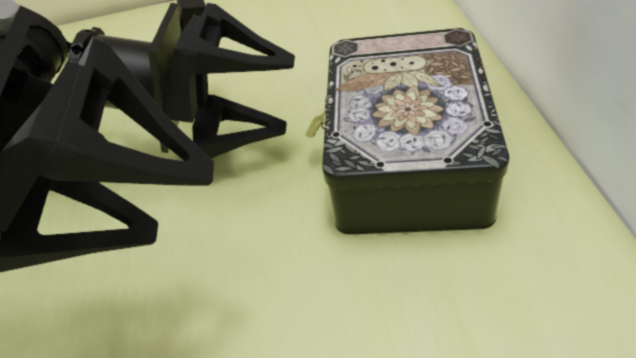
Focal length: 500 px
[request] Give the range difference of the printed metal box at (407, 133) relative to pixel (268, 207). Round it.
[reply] -6 centimeters
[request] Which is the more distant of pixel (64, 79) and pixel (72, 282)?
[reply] Pixel (72, 282)
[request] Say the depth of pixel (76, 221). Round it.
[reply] 45 centimeters
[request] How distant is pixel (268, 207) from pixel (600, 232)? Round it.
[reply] 25 centimeters
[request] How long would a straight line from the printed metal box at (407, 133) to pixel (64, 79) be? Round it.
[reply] 23 centimeters
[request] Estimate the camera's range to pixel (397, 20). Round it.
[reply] 60 centimeters
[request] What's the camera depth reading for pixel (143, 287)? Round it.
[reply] 39 centimeters
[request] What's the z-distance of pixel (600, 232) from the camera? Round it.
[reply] 37 centimeters
